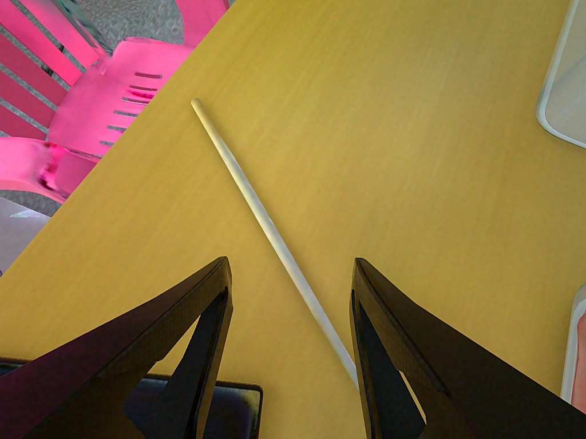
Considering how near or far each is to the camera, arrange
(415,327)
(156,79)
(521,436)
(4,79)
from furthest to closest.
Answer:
(156,79)
(4,79)
(415,327)
(521,436)

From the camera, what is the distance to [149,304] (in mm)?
62

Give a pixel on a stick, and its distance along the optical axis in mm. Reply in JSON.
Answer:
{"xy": [345, 361], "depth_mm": 123}

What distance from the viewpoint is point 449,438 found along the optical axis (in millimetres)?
36

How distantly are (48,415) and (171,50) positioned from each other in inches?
26.56

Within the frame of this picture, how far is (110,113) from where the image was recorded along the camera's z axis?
0.502 meters

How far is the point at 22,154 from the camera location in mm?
221

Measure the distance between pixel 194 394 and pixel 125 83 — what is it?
66.0cm

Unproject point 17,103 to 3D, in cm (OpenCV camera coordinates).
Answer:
(-47.7, -20.0, 42.5)

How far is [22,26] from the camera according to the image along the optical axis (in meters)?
0.418

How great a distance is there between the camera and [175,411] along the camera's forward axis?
7.2cm

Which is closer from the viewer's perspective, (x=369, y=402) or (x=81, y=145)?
(x=369, y=402)

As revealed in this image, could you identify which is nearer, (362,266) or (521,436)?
(521,436)

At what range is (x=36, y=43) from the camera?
440mm

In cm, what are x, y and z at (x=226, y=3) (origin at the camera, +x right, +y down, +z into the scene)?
(-13.4, -43.4, 49.3)

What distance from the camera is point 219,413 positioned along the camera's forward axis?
0.113 m

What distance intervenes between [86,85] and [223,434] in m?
0.682

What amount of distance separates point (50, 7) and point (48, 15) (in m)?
0.013
